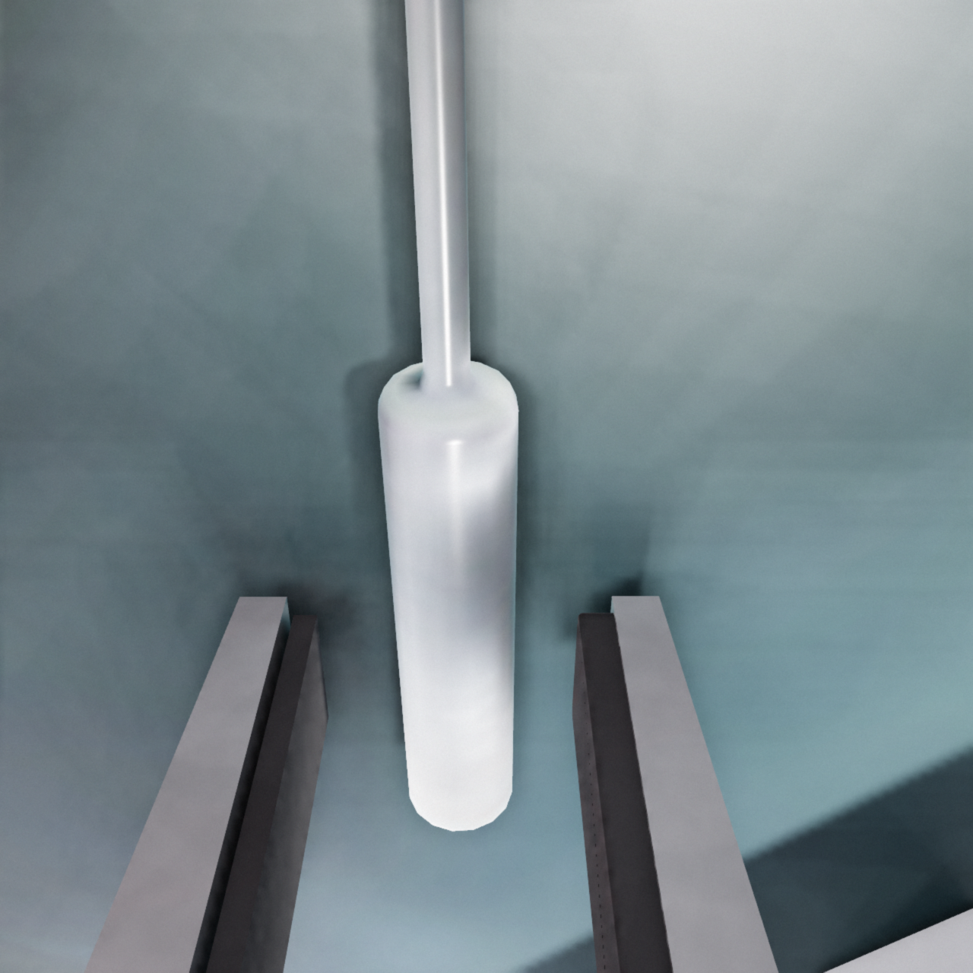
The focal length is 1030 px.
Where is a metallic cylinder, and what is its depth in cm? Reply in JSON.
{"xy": [467, 627], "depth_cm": 8.4}
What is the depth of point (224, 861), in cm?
6.8
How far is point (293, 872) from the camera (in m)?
0.077
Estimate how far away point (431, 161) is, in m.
0.064
